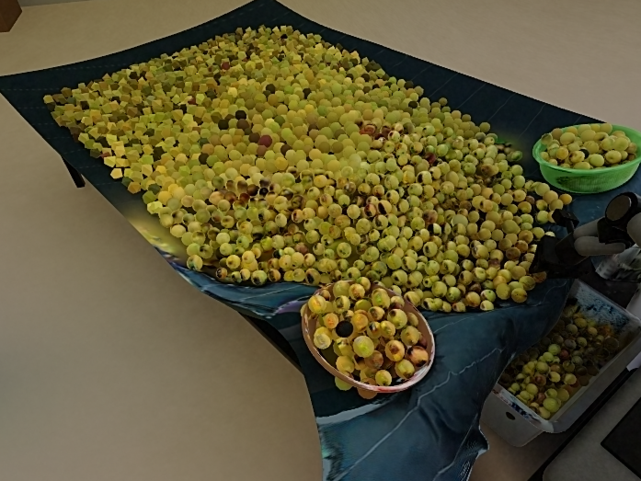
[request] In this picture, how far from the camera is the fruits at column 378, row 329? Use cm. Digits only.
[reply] 72.7
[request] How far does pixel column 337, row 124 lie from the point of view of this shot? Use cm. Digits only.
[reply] 121.6
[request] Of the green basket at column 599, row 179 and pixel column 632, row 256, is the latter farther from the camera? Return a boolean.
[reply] true
